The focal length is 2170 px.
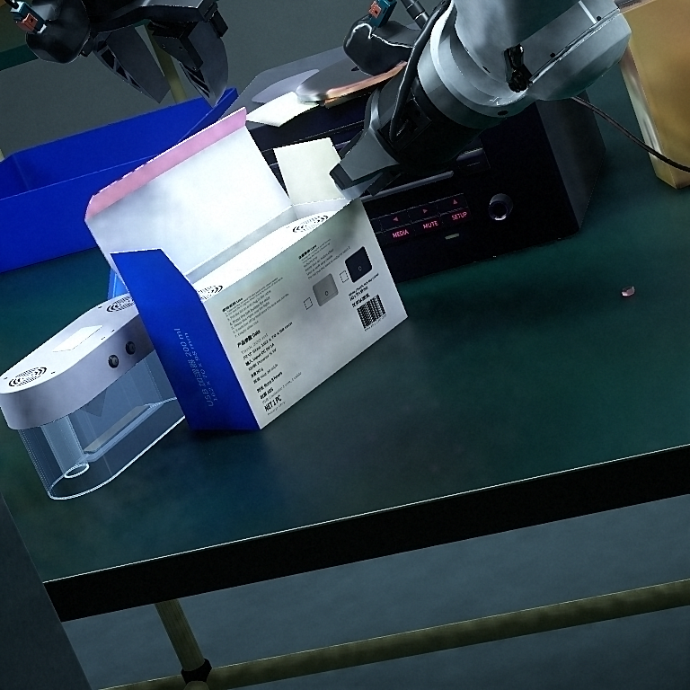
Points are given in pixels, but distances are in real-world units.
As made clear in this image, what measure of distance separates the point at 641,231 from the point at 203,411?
35.1 centimetres

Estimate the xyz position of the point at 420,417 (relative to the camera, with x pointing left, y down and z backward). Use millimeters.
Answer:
(-49, 47, -1417)

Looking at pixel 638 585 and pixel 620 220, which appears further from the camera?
pixel 638 585

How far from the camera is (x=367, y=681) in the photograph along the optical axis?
109.78 inches

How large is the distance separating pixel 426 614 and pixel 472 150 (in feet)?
4.488

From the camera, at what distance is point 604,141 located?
1852 millimetres

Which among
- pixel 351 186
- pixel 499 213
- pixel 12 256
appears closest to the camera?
pixel 351 186

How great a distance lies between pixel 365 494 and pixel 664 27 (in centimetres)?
48.9

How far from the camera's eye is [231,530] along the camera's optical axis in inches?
53.42

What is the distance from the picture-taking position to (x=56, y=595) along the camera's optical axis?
1.392m

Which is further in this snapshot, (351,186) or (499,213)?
(499,213)

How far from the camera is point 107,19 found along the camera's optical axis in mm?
1422

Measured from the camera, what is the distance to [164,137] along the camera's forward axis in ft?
7.551

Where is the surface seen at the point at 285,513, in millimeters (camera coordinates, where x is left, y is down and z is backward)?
(37, 105, -1350)

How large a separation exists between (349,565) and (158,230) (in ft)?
5.366

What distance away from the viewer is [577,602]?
2.396m

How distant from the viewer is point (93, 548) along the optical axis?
1414 millimetres
